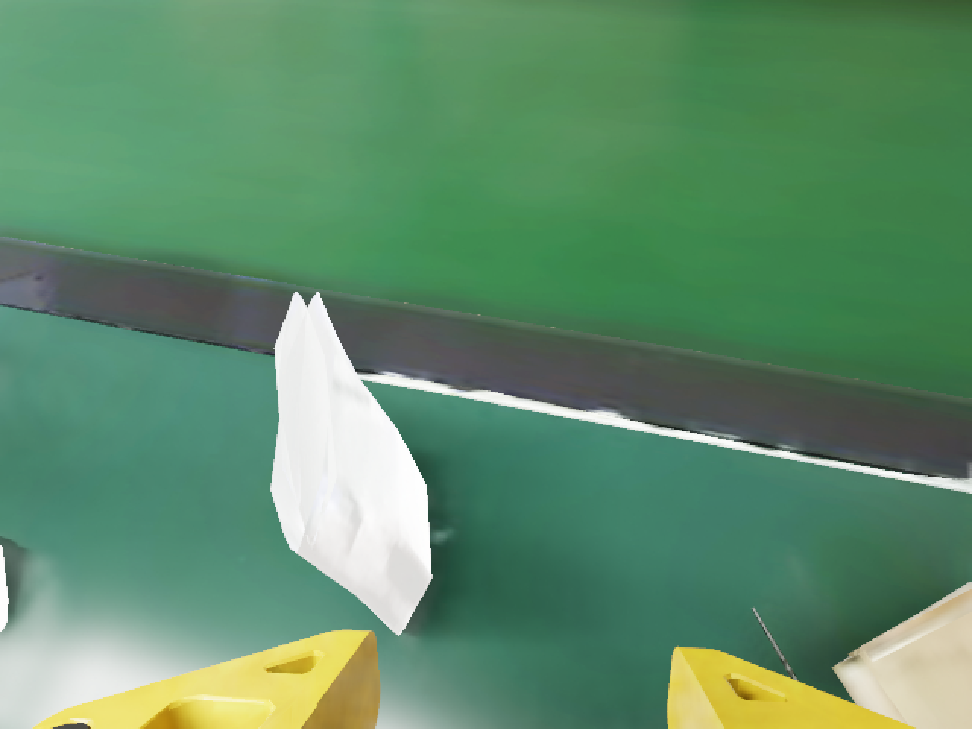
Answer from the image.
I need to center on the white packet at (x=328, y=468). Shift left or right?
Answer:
My answer: left.
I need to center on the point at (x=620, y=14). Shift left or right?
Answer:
My answer: right.
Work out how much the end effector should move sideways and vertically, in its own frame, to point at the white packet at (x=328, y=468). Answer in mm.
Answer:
It's 46 mm left and 11 mm down in the gripper's frame.
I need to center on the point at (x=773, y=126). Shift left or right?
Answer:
My answer: right.
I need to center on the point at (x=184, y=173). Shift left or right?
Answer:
My answer: left.
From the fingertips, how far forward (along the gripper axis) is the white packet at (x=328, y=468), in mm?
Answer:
Something like 67 mm.
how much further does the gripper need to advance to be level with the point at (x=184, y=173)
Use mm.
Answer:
Still 276 mm.
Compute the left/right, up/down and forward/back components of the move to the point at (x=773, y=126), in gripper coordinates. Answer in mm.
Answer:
In the end effector's own frame, reaching the point at (x=773, y=126) takes a move of 107 mm right, 50 mm up and 277 mm forward.
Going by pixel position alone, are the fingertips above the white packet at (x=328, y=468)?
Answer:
No.
